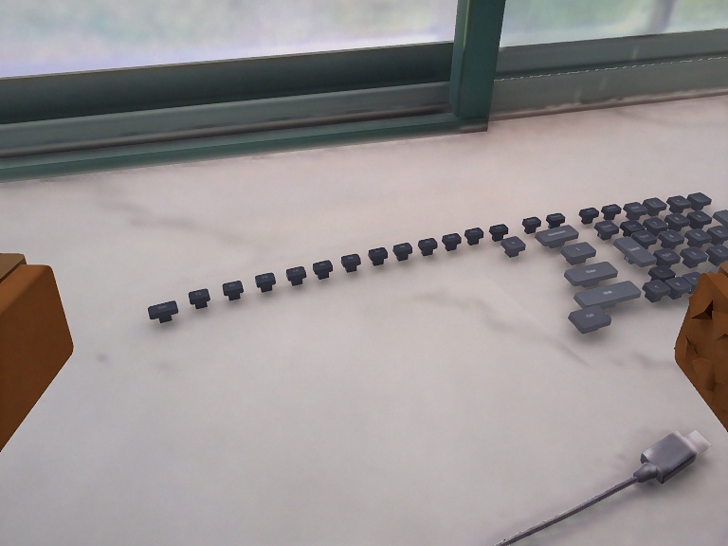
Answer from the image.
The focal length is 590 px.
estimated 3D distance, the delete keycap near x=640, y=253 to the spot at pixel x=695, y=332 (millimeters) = 444
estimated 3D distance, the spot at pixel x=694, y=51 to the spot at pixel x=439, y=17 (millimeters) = 328
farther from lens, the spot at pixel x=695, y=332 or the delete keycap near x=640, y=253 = delete keycap near x=640, y=253
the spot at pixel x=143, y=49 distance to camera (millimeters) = 607
